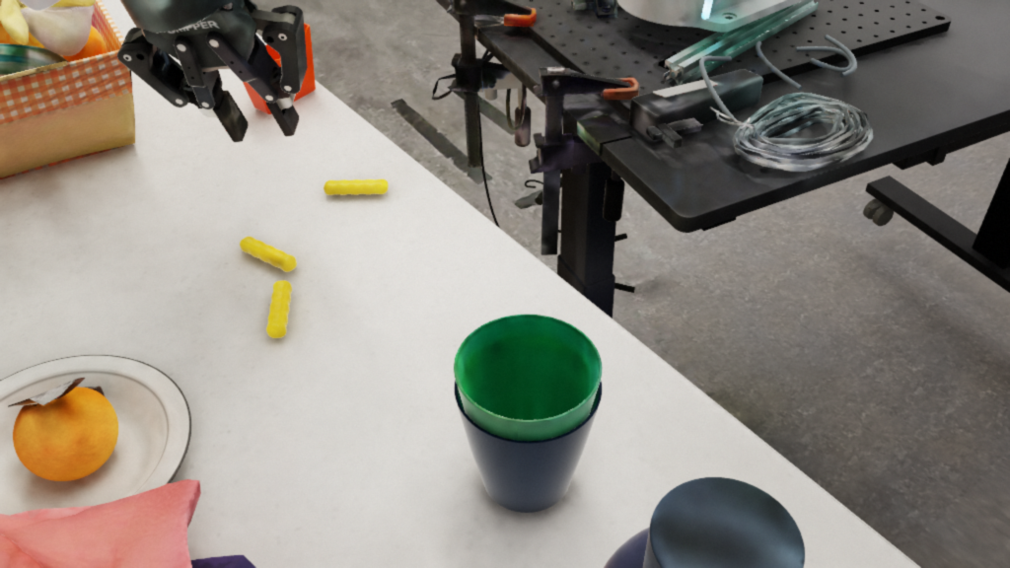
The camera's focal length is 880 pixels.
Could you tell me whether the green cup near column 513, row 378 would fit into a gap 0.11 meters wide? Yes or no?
Yes
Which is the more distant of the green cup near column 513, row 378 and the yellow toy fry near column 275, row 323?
yellow toy fry
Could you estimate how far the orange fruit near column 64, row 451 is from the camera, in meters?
0.51
